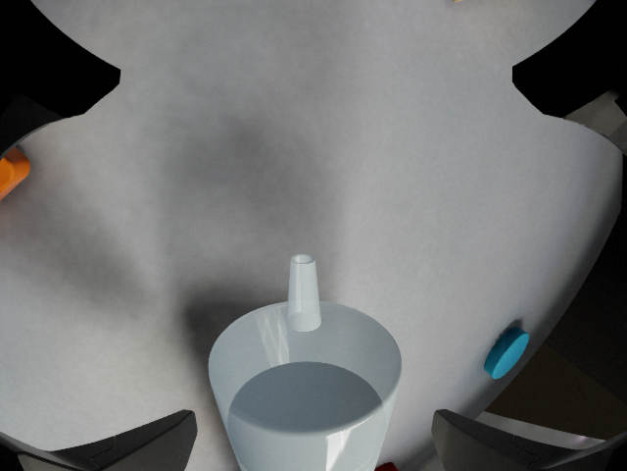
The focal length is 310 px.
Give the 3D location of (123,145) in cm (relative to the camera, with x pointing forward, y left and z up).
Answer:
(8.8, 6.4, 3.0)

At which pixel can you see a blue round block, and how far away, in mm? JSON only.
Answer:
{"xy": [499, 353], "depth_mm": 230}

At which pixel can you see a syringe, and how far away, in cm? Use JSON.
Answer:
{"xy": [320, 362], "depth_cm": 8.6}

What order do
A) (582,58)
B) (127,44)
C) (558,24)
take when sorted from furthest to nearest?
(558,24), (127,44), (582,58)

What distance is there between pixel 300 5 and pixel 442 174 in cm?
10.1

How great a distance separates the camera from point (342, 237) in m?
0.134

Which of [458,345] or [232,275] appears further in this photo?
[458,345]

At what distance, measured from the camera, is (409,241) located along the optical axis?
150 mm

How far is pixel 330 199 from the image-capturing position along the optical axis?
0.125 meters

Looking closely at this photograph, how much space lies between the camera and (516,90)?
0.146 meters

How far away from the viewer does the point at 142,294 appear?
108 mm

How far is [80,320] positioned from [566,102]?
148 mm

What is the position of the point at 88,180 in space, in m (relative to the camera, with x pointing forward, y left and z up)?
(0.087, 0.077, 0.019)

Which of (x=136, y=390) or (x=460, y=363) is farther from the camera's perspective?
(x=460, y=363)

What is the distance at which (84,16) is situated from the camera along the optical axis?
65 mm

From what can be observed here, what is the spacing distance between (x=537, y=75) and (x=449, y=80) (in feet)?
0.463

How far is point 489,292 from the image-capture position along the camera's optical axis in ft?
0.656

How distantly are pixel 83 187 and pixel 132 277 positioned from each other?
0.038m

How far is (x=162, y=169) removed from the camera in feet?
0.316
